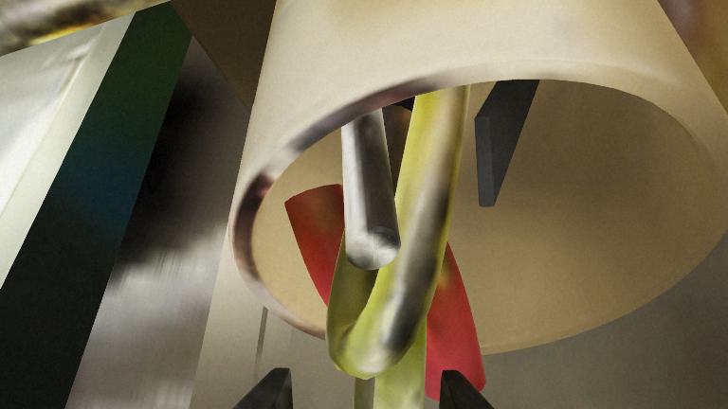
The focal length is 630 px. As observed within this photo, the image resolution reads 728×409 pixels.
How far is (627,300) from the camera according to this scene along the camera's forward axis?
0.124 metres

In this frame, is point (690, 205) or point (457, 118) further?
point (690, 205)

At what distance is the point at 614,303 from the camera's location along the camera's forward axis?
126 mm

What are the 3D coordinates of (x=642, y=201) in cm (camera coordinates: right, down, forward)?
(5.6, -0.1, 12.6)

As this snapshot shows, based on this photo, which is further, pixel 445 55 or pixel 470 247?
pixel 470 247

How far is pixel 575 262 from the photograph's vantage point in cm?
13.8

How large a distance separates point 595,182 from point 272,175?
3.22 inches

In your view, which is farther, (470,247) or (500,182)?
(470,247)

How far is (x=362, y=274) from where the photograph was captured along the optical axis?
9.6 centimetres

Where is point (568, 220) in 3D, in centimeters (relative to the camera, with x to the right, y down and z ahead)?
(4.7, 0.4, 14.6)

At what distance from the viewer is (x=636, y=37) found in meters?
0.084

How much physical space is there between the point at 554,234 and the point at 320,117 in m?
0.081

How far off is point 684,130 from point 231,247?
7.9 cm

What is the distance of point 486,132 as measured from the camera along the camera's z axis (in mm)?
111

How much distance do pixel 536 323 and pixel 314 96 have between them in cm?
7.7

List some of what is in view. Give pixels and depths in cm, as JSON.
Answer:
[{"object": "silver pen", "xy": [380, 244], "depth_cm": 7.1}]

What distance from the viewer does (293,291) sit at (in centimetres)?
12.8

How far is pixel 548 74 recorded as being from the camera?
0.260 feet
